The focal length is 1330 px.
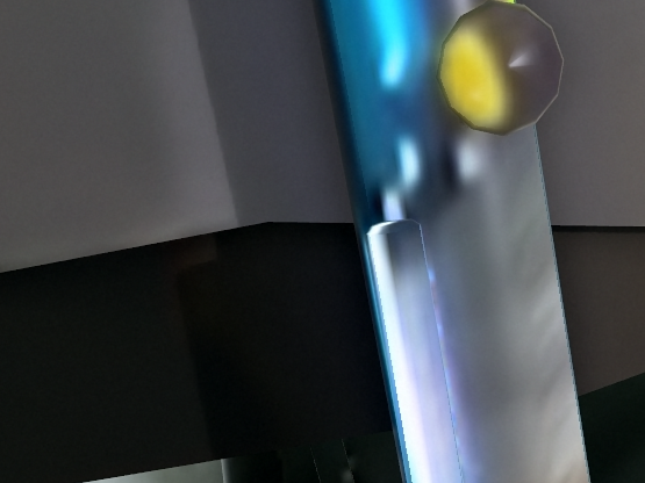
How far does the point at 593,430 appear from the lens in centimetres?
75.0

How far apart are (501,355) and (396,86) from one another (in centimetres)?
3.0

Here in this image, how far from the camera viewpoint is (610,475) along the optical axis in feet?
2.469

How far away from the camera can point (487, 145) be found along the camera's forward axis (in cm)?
13.9

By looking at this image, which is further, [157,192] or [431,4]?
[157,192]

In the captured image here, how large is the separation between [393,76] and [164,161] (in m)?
0.033

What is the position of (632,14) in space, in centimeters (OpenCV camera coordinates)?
(3.6, -2.6, 15.8)

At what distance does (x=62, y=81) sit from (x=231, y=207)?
2.5cm

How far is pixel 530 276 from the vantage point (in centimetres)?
14.2

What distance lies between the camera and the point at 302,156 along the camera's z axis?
158 millimetres

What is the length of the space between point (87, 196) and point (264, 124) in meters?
0.023

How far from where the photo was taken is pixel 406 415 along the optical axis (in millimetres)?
141

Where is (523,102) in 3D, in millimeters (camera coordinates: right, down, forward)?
(20, -14, 135)

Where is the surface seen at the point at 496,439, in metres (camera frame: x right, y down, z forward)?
(0.018, 0.021, 0.142)

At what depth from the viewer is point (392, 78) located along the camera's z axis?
13.8 centimetres

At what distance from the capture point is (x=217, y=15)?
0.155 metres

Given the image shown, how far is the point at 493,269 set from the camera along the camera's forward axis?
0.140 meters
